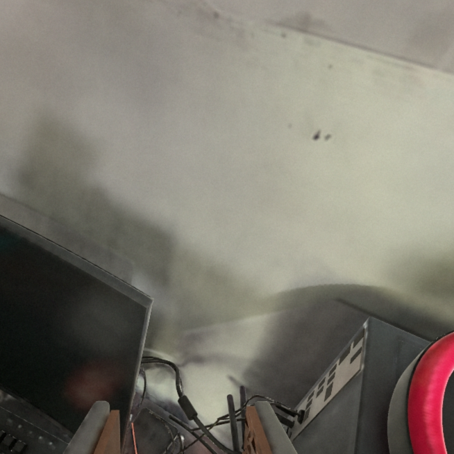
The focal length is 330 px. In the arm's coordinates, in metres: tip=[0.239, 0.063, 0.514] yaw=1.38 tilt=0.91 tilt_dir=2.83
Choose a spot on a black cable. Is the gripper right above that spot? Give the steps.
Black cable: at (193, 413)
Where the gripper would land: below the picture
Gap right in the picture ≈ 0.057 m
Gap up in the picture ≈ 0.127 m
Picture right, in the arm's axes = (cos(yaw), sin(yaw)) = (cos(1.38), sin(1.38)) = (0.190, 0.982)
Picture up, in the arm's axes = (-sin(yaw), cos(yaw)) = (-0.982, 0.190)
Move = gap right × picture right + gap up × picture up = 0.057 × (0.190, 0.982) + 0.127 × (-0.982, 0.190) = (-0.114, 0.080) m
Goal = tip + move = (0.239, 0.063) + (-0.114, 0.080) = (0.125, 0.143) m
Distance to move = √((-0.114)² + 0.080²) = 0.139 m
Lined up (within 0.02 m)? 0.139 ≥ 0.02, so no
